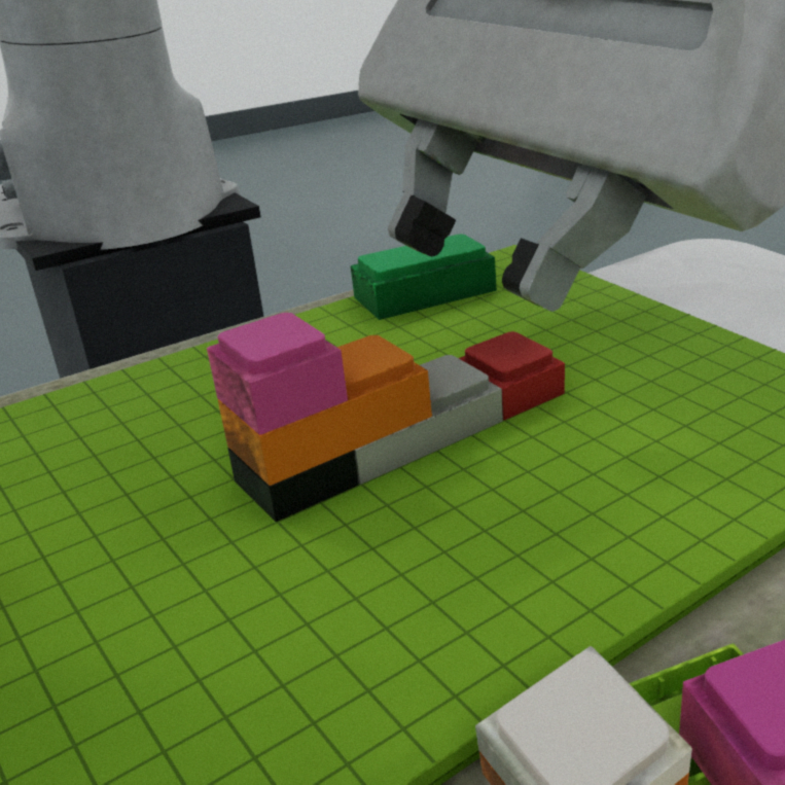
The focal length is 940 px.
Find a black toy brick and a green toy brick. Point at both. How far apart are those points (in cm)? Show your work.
Black toy brick: pixel (332, 474), depth ≈ 31.6 cm
Green toy brick: pixel (424, 287), depth ≈ 44.8 cm
Difference in the image plane ≈ 7.9 cm
Depth difference = 44.8 − 31.6 = 13.2 cm
Distance = √(difference in the image plane² + depth difference²) = √(7.9² + 13.2²) = 15.4 cm
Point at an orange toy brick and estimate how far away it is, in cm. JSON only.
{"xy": [379, 381], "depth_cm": 31.7}
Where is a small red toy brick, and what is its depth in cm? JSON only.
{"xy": [537, 375], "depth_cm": 36.3}
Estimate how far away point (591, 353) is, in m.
0.408
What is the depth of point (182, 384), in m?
0.392
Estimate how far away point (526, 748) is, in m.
0.186
